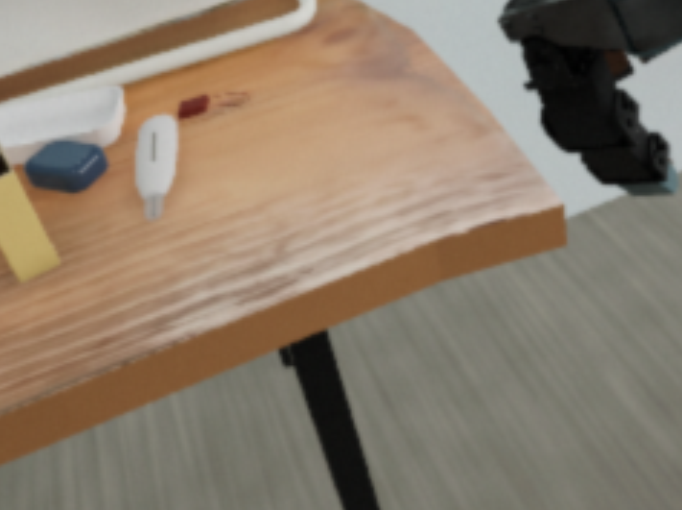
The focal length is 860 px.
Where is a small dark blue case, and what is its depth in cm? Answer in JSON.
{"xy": [73, 162], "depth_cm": 71.9}
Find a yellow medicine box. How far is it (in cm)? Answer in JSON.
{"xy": [10, 206], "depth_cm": 60.7}
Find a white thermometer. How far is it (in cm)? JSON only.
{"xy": [159, 168], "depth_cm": 71.1}
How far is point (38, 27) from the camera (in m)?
0.83
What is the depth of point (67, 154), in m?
0.73
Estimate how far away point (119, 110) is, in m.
0.79
